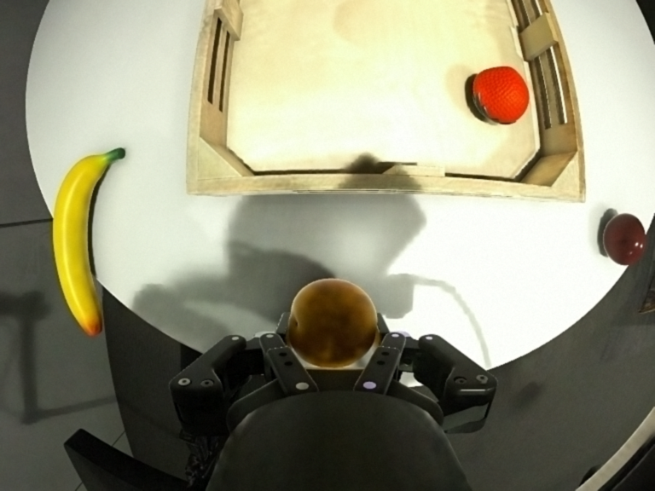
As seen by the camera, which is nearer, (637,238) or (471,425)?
(471,425)

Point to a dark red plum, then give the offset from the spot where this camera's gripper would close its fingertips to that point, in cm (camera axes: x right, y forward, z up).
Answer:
(617, 244), offset (28.3, -2.2, 5.8)

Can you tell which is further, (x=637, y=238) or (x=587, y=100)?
(x=587, y=100)

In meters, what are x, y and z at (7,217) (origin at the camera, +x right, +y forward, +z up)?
(-0.950, 0.463, 0.082)

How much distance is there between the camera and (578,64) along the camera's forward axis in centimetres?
18.2

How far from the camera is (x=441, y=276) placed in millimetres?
216

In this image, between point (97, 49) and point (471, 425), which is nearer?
point (471, 425)

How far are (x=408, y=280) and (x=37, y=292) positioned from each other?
113.9cm

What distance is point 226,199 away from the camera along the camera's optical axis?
21.1cm

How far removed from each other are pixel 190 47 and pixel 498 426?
1738mm

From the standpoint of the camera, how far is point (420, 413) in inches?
2.58

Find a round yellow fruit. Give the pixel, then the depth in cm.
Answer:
[342,332], 15.5 cm

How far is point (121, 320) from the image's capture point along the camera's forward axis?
1021mm

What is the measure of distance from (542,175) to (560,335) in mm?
1365

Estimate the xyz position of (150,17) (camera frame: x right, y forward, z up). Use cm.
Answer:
(-18.0, 18.6, 23.2)

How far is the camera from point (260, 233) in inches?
8.45

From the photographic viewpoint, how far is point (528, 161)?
196 millimetres

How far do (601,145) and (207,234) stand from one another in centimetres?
40.3

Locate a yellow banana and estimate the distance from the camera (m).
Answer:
(78, 214), 0.189 m

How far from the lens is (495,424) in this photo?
42.60 inches

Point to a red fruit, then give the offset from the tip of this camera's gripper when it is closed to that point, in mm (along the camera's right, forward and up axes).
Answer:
(506,89), offset (123, -47, 167)
